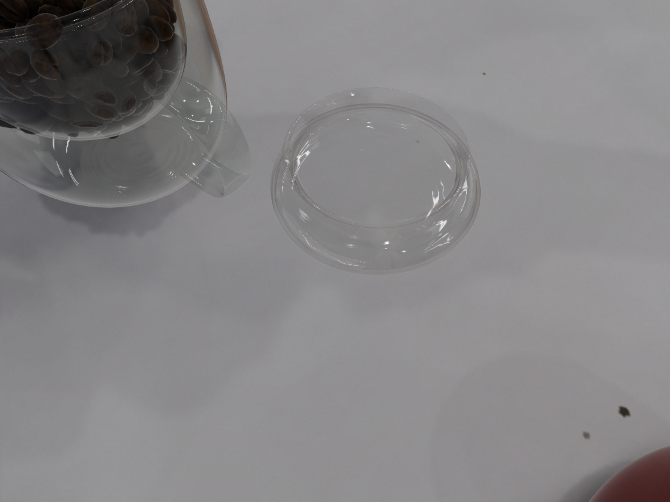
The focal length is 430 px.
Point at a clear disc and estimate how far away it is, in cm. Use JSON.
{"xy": [353, 172], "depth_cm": 19.8}
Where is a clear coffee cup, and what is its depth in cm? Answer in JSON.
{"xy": [75, 88], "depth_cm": 12.0}
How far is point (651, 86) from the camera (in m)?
0.237
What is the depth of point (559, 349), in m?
0.166
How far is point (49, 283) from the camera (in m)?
0.168
